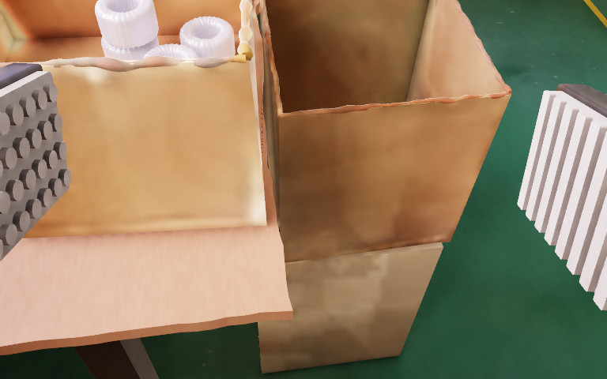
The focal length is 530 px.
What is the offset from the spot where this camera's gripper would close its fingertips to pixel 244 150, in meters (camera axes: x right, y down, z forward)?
(-0.048, -0.018, 0.335)

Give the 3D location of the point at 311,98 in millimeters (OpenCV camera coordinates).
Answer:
(15, -170, 991)

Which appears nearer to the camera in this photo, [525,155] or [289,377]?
[289,377]

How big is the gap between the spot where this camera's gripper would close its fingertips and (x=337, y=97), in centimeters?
90.9

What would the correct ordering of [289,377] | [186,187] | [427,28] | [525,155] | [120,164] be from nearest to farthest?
[120,164], [186,187], [427,28], [289,377], [525,155]

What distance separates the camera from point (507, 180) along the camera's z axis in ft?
5.08

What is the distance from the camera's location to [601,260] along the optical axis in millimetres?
72

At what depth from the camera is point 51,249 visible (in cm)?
48.8

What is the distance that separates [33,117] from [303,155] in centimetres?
57.7

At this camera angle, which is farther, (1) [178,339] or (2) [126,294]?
(1) [178,339]

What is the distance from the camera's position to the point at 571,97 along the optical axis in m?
0.09

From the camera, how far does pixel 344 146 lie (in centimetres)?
65.9

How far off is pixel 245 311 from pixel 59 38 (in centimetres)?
46.9

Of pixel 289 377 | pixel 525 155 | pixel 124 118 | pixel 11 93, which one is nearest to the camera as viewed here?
pixel 11 93

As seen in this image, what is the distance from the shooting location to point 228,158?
44.5cm

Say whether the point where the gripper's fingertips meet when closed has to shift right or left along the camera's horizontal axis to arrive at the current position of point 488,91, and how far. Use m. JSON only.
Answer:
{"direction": "right", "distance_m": 0.241}

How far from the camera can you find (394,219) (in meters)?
0.80

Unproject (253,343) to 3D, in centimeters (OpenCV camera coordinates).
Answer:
(-11.3, 34.9, 120.2)

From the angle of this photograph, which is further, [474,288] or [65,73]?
[474,288]

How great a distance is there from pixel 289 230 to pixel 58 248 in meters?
0.35

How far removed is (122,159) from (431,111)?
372 millimetres

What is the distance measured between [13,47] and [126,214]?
349mm

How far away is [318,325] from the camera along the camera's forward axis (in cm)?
101.8

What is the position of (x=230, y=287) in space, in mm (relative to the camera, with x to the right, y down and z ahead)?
(-64, 87, 468)

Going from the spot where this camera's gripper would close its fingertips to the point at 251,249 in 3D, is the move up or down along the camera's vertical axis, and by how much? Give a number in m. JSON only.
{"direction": "down", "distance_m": 0.070}

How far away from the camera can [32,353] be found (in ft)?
3.85

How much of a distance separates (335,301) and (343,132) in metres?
0.41
